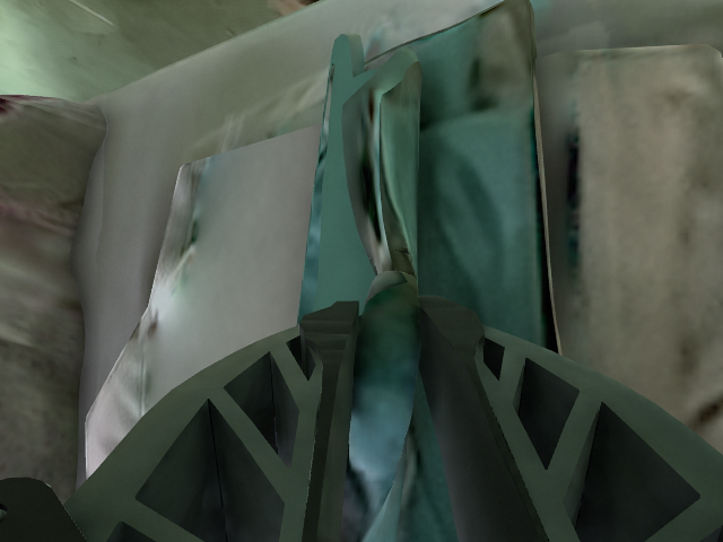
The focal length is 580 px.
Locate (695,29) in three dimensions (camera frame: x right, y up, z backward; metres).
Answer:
(0.087, 0.063, -0.151)

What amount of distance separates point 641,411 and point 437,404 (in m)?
0.031

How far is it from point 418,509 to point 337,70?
134 mm

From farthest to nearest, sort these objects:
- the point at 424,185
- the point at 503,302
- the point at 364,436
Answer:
1. the point at 424,185
2. the point at 503,302
3. the point at 364,436

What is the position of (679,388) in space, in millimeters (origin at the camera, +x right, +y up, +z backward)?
(61, -22, -110)

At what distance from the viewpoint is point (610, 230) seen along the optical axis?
0.126m

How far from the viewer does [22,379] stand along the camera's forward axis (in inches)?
11.15

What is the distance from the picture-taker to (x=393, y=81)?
135mm

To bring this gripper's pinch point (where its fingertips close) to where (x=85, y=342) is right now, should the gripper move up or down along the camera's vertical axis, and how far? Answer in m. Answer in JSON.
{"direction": "down", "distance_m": 0.028}

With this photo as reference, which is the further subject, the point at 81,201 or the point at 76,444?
the point at 81,201

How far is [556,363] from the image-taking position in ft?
0.234

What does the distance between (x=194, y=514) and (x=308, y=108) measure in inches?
8.18

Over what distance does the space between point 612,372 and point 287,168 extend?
0.420 ft

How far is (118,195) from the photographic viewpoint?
0.342 m

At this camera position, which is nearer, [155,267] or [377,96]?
[377,96]

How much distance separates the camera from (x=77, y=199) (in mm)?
366

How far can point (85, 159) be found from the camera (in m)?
0.372

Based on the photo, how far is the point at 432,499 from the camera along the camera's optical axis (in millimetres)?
131

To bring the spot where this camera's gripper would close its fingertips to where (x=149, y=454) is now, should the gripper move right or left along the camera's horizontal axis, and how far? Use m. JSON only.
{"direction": "left", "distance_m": 0.024}

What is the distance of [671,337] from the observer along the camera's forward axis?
0.113m

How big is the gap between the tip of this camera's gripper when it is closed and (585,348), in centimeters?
4.8

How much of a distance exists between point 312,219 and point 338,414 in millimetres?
115

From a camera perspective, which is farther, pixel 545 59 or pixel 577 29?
pixel 577 29

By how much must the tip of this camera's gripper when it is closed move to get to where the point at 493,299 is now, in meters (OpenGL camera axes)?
(0.026, 0.006, -0.030)

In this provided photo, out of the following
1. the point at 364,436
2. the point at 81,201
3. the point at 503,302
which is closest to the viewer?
the point at 364,436

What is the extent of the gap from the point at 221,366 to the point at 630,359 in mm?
85

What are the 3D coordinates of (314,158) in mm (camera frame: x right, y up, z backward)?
(-16, 38, -195)
